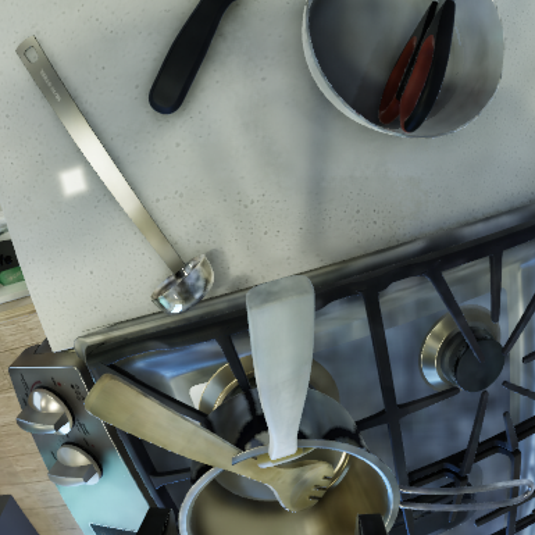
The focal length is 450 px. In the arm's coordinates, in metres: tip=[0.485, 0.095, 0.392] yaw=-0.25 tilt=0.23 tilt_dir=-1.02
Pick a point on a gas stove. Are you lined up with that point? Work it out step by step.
Gas stove: at (482, 245)
Spot straight below the gripper: (226, 266)
Offset right in the image ≈ 0.229 m
Offset up in the image ≈ 0.019 m
Image right, in the arm's axes = (cos(yaw), sin(yaw)) = (cos(-0.25), sin(-0.25)) = (0.969, -0.247)
Image up, in the arm's axes = (-sin(yaw), cos(yaw)) = (0.247, 0.969)
Move = offset right · image right + offset up · image up = 0.229 · (0.969, -0.247) + 0.019 · (0.247, 0.969) = (0.227, -0.038) m
Goal = tip + move = (0.485, 0.095) + (0.227, -0.038) = (0.712, 0.057) m
Length of the move = √(0.227² + (-0.038)²) = 0.230 m
Lined up (within 0.02 m)? 0.230 ≥ 0.02, so no
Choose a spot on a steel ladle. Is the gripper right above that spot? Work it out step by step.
Steel ladle: at (192, 289)
Spot straight below the gripper: (226, 266)
Offset right in the image ≈ -0.028 m
Offset up in the image ≈ -0.003 m
Image right, in the arm's axes = (cos(yaw), sin(yaw)) = (cos(-0.25), sin(-0.25)) = (0.969, -0.247)
Image up, in the arm's axes = (-sin(yaw), cos(yaw)) = (0.247, 0.969)
Move = offset right · image right + offset up · image up = -0.028 · (0.969, -0.247) + (-0.003) · (0.247, 0.969) = (-0.028, 0.004) m
Goal = tip + move = (0.485, 0.095) + (-0.028, 0.004) = (0.457, 0.099) m
Length of the move = √((-0.028)² + 0.004²) = 0.028 m
Lined up (within 0.02 m)? 0.028 ≥ 0.02, so no
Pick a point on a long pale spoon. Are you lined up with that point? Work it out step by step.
Long pale spoon: at (277, 320)
Spot straight below the gripper: (226, 266)
Offset right in the image ≈ 0.008 m
Offset up in the image ≈ 0.055 m, ignoring height (the point only appears below the landing spot because of the viewpoint)
Image right, in the arm's axes = (cos(yaw), sin(yaw)) = (cos(-0.25), sin(-0.25)) = (0.969, -0.247)
Image up, in the arm's axes = (-sin(yaw), cos(yaw)) = (0.247, 0.969)
Move = offset right · image right + offset up · image up = 0.008 · (0.969, -0.247) + 0.055 · (0.247, 0.969) = (0.021, 0.051) m
Goal = tip + move = (0.485, 0.095) + (0.021, 0.051) = (0.506, 0.146) m
Length of the move = √(0.021² + 0.051²) = 0.055 m
Lined up (within 0.02 m)? 0.055 ≥ 0.02, so no
